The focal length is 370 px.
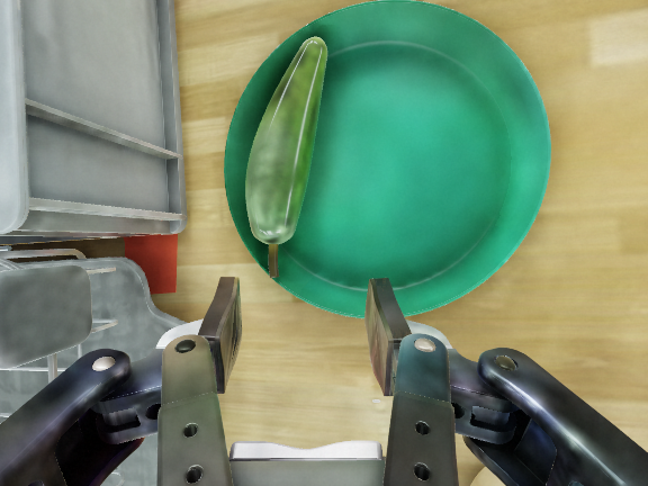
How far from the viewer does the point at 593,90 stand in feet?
0.71

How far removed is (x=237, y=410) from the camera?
25.4cm

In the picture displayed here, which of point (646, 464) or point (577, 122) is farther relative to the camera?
point (577, 122)

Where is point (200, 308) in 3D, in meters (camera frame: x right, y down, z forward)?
(-0.089, 0.047, 0.260)

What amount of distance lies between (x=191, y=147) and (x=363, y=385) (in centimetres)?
20.3

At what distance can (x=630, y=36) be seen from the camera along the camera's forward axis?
0.703 feet

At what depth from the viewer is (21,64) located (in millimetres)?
147

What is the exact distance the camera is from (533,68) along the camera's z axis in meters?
0.22

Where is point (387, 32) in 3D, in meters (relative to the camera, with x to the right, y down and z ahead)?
(0.038, -0.129, 0.228)

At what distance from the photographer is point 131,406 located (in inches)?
3.42

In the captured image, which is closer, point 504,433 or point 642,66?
point 504,433

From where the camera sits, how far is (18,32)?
146mm

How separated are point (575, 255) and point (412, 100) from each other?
0.427ft

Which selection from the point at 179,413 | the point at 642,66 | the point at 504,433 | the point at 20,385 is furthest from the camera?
the point at 20,385

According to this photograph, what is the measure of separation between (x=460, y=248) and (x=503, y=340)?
0.195ft

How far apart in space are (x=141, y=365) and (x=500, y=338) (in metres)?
0.20

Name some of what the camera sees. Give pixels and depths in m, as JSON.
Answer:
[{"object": "grey dish rack", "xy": [36, 313], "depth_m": 0.154}, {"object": "green vegetable", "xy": [269, 204], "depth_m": 0.210}]

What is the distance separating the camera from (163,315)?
237mm
